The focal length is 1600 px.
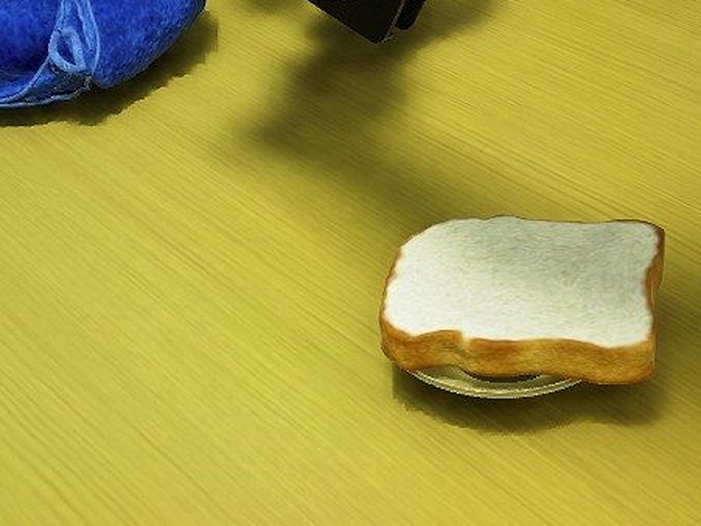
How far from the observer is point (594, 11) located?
0.895m

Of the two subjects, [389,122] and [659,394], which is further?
[389,122]

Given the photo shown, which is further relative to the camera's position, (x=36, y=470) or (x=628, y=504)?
(x=36, y=470)

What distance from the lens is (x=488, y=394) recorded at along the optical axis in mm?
574

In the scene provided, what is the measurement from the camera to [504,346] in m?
0.572

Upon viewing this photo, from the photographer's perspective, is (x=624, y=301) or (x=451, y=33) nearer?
(x=624, y=301)

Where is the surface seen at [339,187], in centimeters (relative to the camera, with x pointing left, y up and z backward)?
(0.5, 3.5, -75.0)

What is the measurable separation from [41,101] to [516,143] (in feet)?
0.803

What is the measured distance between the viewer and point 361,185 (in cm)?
75.0

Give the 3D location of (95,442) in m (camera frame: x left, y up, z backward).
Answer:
(0.096, -0.068, -0.602)

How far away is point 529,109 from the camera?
2.629 feet

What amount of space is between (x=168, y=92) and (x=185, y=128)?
44 millimetres

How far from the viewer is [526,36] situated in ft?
2.868

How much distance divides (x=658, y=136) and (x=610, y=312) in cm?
21.0

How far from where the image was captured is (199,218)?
736 mm

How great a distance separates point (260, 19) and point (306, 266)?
0.269 metres

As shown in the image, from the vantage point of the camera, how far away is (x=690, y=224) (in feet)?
2.292
